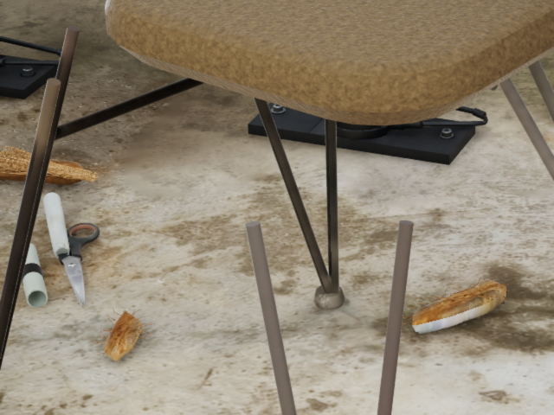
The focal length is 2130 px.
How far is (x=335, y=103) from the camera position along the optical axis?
1207 millimetres

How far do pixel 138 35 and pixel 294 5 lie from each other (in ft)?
0.314

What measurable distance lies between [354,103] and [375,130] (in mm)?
830

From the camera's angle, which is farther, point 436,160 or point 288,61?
point 436,160

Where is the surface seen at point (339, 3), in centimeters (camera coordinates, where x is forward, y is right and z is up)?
(128.6, 3.8, 12.4)

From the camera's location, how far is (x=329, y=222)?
1.702 m

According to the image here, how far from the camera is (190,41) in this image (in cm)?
126.4

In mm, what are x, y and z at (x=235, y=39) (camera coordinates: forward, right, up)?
(1249, -25, 99)

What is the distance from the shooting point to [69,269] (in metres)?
1.841

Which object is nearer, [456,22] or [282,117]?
[456,22]

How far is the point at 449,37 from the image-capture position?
1.231 meters

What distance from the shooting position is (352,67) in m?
1.204

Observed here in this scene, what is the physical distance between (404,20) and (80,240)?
0.686 meters

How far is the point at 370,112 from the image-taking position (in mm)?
1204

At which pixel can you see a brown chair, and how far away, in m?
[240,54], 1.242 m

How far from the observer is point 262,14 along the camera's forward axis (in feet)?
4.185

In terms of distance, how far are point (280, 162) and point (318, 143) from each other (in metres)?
0.421
